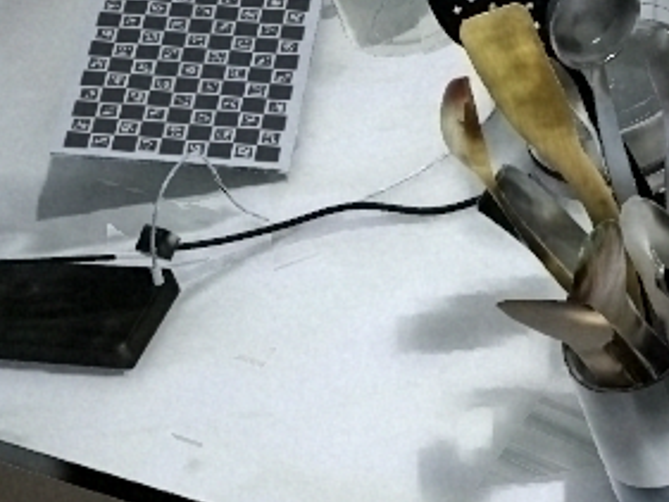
Measured from the camera, the closer of pixel (272, 162) and the wooden spoon seen at (465, 134) is the wooden spoon seen at (465, 134).
Judging by eye, the chequered board seen at (213, 65) is 287 centimeters from the camera.
The depth of the wooden turner seen at (544, 113) is 235 centimeters.
Of pixel (120, 82) and pixel (658, 227), the one in front from the camera's view is pixel (658, 227).
Seen from the camera, pixel (655, 155) lies at a depth of 260 centimeters.
